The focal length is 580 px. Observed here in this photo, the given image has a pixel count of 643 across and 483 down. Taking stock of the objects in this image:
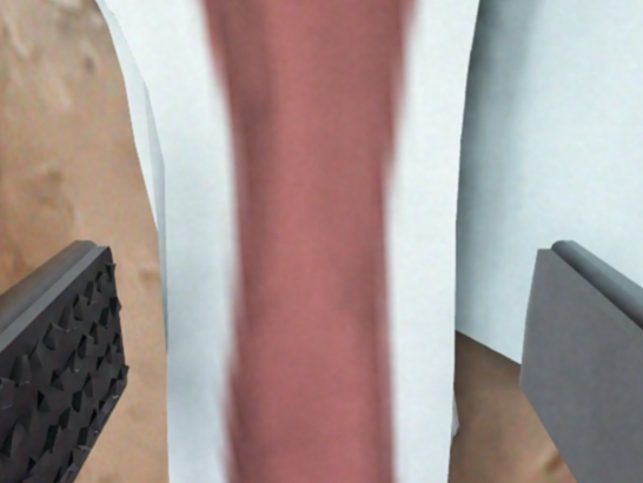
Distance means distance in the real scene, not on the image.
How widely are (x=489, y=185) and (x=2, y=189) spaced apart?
134 mm

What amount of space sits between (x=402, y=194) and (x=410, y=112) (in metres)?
0.013

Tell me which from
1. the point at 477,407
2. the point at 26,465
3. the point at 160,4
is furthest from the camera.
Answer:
the point at 477,407

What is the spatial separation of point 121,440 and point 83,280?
0.121m

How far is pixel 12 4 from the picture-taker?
0.474 ft

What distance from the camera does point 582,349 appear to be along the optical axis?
7.3cm

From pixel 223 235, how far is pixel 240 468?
5.0 centimetres

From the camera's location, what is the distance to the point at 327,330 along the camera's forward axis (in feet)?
0.323

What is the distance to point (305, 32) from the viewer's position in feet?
0.292

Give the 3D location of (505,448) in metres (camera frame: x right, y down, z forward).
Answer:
(0.044, 0.049, 0.138)

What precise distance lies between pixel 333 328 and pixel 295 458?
0.104 ft

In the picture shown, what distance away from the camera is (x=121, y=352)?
0.305 ft

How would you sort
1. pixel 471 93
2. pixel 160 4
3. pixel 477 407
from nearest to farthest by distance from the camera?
pixel 160 4, pixel 471 93, pixel 477 407

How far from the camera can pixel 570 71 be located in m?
0.101

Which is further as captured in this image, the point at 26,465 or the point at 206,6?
the point at 206,6

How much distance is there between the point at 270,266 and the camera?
0.094 metres

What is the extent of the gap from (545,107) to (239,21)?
5.6cm

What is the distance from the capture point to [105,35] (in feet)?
0.455

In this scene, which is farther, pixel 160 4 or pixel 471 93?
pixel 471 93

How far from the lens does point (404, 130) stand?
90 mm

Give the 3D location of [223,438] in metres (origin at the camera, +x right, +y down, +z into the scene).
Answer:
(-0.018, 0.037, 0.107)

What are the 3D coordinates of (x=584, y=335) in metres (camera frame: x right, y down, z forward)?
(0.033, 0.012, 0.073)

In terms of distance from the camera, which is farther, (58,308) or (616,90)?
(616,90)
